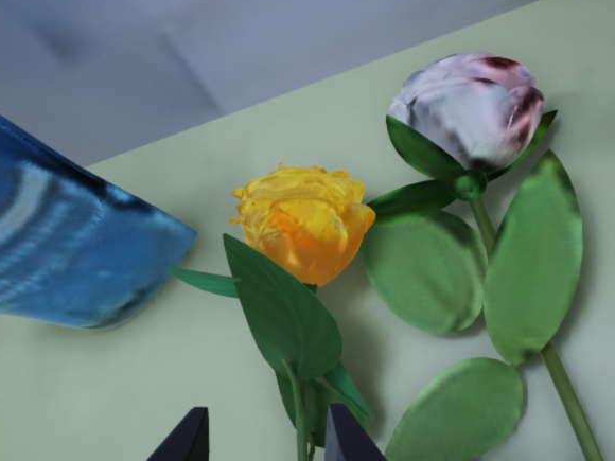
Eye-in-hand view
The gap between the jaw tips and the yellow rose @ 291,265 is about seven centimetres.
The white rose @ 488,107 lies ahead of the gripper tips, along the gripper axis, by eight centimetres.
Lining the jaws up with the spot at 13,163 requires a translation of nine centimetres left and three centimetres up.
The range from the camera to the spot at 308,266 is seventeen centimetres.
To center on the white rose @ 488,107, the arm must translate right.
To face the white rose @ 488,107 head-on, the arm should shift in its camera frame up.
